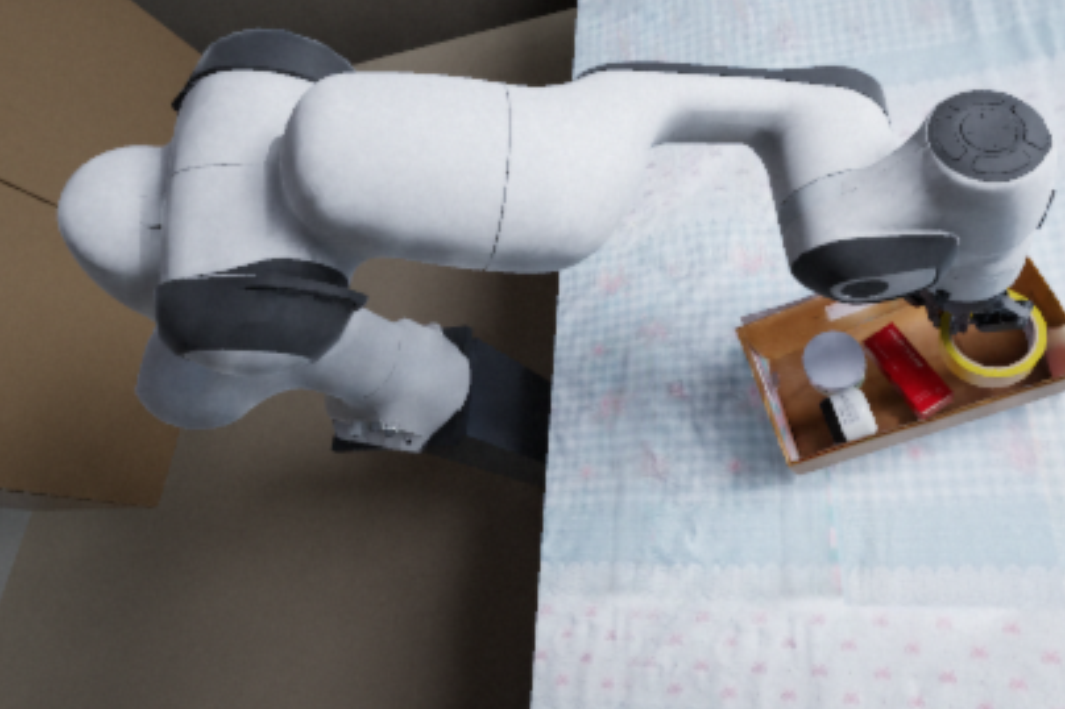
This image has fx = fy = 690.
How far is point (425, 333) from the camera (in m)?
0.956
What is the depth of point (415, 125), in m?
0.349
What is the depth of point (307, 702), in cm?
141.5
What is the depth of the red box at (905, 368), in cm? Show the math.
Actual span ≈ 10.1 cm
Edges: (875, 332), (938, 408)
Apparent span = √((938 − 875)² + (408 − 332)²) = 99 px
Distance = focal length × actual span ÷ apparent span = 690 × 10.1 ÷ 99 = 70.4 cm
